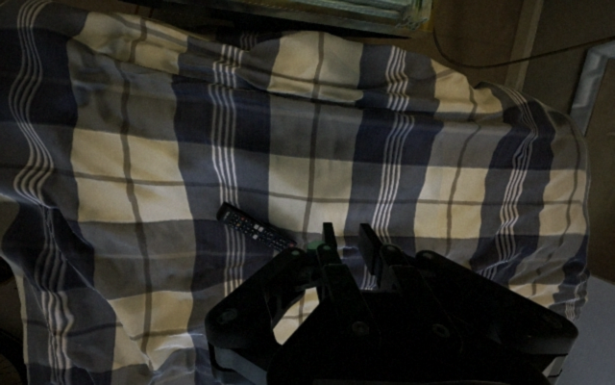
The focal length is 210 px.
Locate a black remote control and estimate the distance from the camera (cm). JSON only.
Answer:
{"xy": [238, 222], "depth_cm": 41.2}

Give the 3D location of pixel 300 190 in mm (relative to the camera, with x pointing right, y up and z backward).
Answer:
(-13, 4, -396)

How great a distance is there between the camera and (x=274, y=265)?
106 millimetres

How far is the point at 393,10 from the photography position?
1.109ft

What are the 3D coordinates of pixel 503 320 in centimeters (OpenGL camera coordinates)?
(7.3, -4.8, -7.9)

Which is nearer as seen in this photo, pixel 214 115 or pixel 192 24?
pixel 214 115

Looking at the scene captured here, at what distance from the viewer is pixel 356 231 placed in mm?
444

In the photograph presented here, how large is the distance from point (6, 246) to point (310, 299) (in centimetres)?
53.4

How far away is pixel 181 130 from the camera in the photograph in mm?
355

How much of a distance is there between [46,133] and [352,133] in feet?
1.621

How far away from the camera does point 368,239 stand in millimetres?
143

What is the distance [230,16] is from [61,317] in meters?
0.593

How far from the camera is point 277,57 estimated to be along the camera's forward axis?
37.8cm

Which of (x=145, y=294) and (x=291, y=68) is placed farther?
(x=145, y=294)

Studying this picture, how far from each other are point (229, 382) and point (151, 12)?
1298mm

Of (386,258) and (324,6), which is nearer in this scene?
(386,258)

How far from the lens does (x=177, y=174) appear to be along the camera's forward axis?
37.4 centimetres

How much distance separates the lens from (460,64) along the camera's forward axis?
0.412m
